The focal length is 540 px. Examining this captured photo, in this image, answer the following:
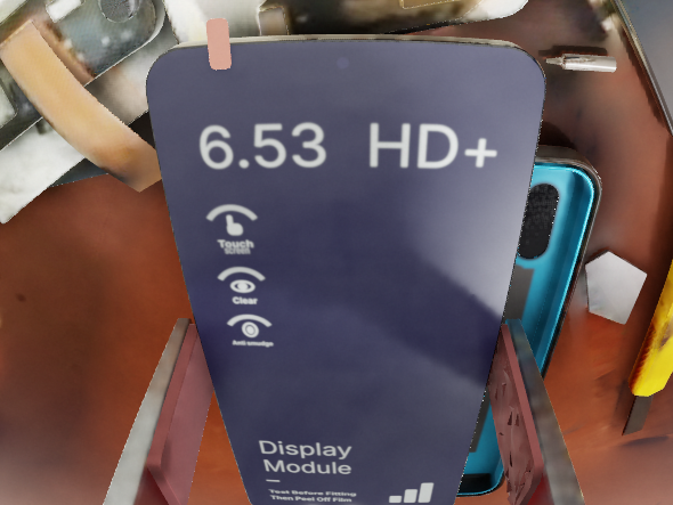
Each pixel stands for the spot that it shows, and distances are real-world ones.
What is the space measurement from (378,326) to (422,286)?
0.016 meters

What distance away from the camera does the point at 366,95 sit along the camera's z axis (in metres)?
0.094

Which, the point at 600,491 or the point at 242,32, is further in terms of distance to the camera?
the point at 600,491

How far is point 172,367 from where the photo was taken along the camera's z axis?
0.120 m

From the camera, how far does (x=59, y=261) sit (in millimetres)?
172

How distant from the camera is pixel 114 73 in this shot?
4.55 inches

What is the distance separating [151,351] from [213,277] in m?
0.092

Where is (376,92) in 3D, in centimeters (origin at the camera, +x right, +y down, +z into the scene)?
(0.7, -2.9, 9.4)

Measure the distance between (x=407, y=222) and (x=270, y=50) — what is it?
0.044 metres

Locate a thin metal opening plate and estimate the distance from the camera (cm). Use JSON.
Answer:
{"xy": [624, 282], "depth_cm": 16.3}

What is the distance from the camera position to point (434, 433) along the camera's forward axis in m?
0.150

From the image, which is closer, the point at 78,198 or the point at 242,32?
the point at 242,32

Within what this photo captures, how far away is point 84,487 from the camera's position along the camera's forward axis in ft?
0.875

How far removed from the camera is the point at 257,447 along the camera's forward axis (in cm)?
15.8

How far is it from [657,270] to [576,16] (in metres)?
0.093

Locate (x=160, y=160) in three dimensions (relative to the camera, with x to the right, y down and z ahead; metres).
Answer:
(-0.035, -0.019, 0.103)

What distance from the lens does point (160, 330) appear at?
0.188 meters

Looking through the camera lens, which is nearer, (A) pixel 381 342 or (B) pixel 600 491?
(A) pixel 381 342
